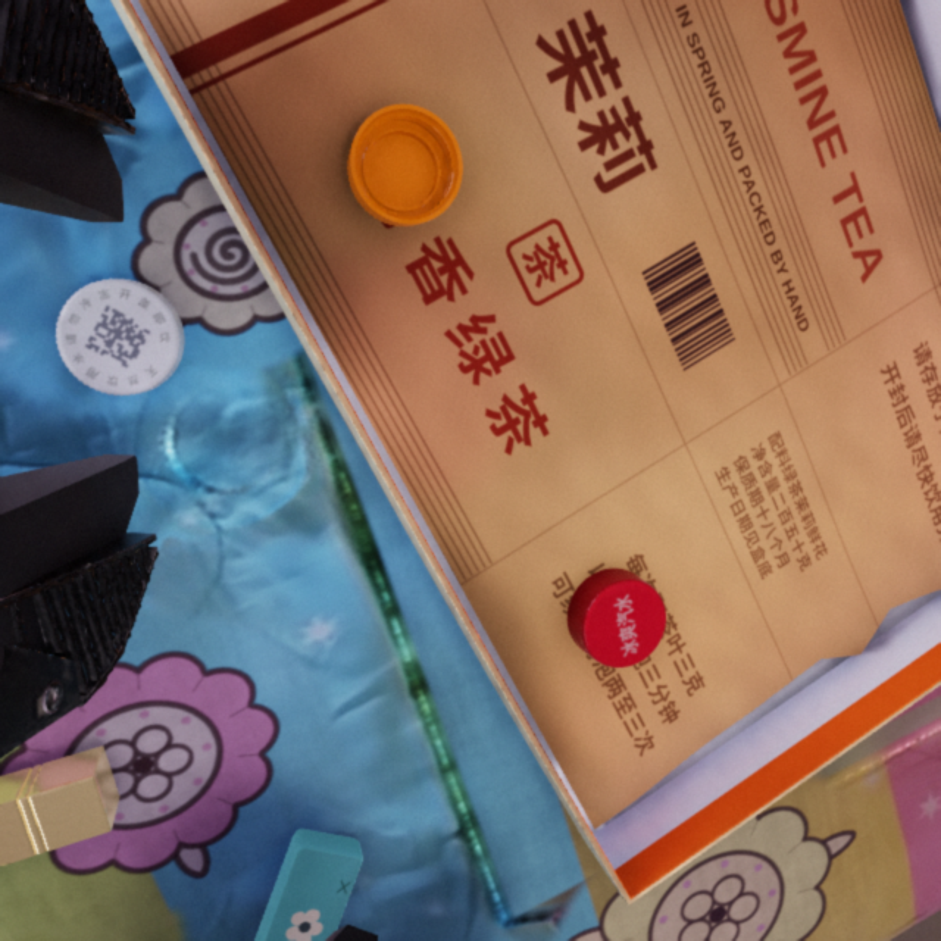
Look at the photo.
From the hand camera, give the light orange bottle cap near (419, 183)'s vertical offset from the gripper centerline. I need it in centimeters. Round it.
Answer:
up by 4 cm
you're the gripper. is the turquoise rectangular box near (293, 907) less than 10 cm from your fingertips?
Answer:
no
does the gripper need to shift left to line up with the long beige box near (65, 802)
Answer:
yes
Gripper needs to face the red bottle cap near (603, 621). What's the shift across and up/down (centimeters)? Round it.
Answer:
right by 12 cm; down by 9 cm
Work out how far left or right the spot at (630, 709) is from the claw. I need it in centimeters. Round it.
Answer:
right by 13 cm
Please check if the fingers are aligned to the white bottle cap near (136, 358) within 2.2 cm.
Answer:
yes
Relative to the gripper's current aim, how far over and up or down is the spot at (719, 90) (centimeters)? Round it.
Answer:
right by 15 cm; up by 8 cm
With depth held fixed, what translation aligns the gripper with the spot at (793, 3) (centimeters)? Round it.
Answer:
right by 18 cm; up by 10 cm
